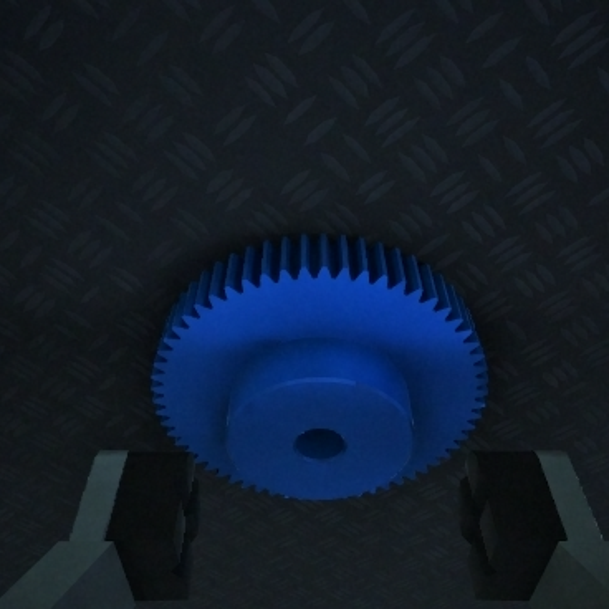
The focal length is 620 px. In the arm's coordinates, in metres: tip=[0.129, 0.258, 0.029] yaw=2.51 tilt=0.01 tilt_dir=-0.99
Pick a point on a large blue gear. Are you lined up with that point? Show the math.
Large blue gear: at (348, 341)
Going straight down, the gripper lands at: (326, 362)
Gap right in the picture ≈ 0.003 m
Gap up in the picture ≈ 0.016 m
Picture right, in the arm's axes = (cos(yaw), sin(yaw)) = (cos(2.51), sin(2.51)) = (-0.807, 0.590)
Picture up, in the arm's axes = (-sin(yaw), cos(yaw)) = (-0.590, -0.807)
Move = gap right × picture right + gap up × picture up = 0.003 × (-0.807, 0.590) + 0.016 × (-0.590, -0.807) = (-0.012, -0.011) m
Target = tip + move = (0.129, 0.258) + (-0.012, -0.011) = (0.117, 0.247) m
Length of the move = √((-0.012)² + (-0.011)²) = 0.016 m
Lined up (within 0.02 m)? 0.016 < 0.02, so yes
